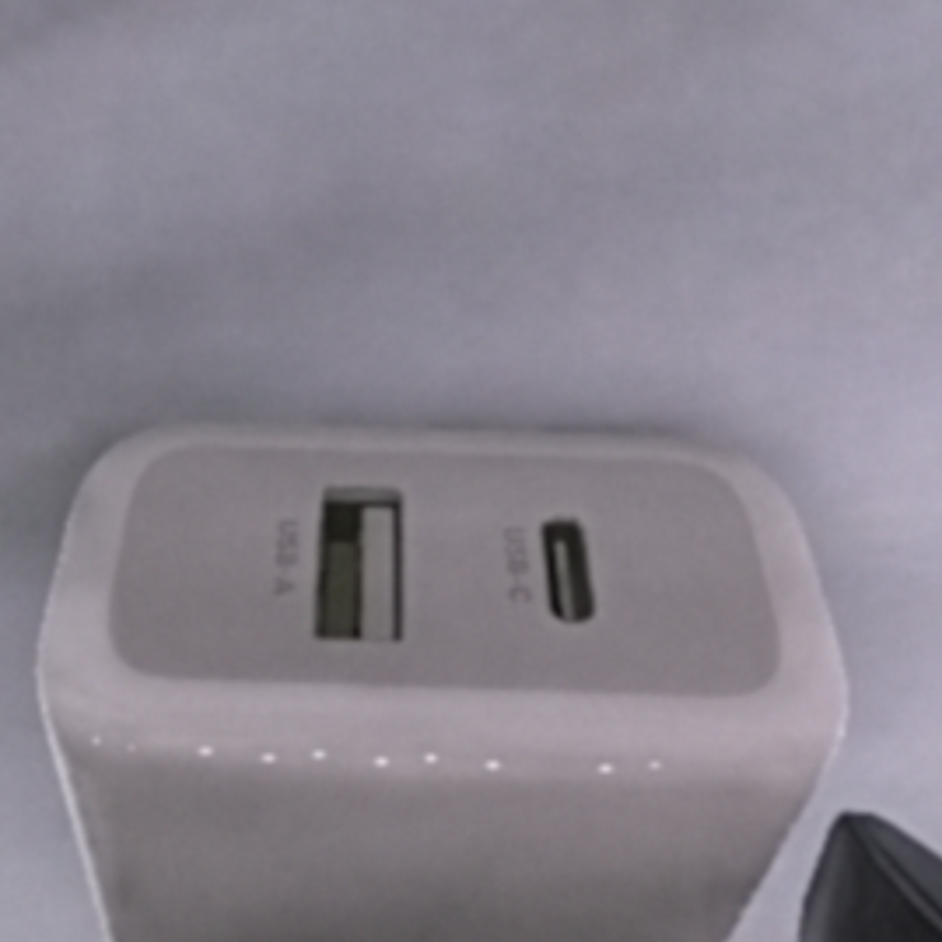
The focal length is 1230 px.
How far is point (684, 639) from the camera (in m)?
0.071
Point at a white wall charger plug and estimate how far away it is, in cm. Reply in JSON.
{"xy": [418, 772], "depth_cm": 6.7}
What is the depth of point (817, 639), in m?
0.071
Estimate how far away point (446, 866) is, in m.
0.074
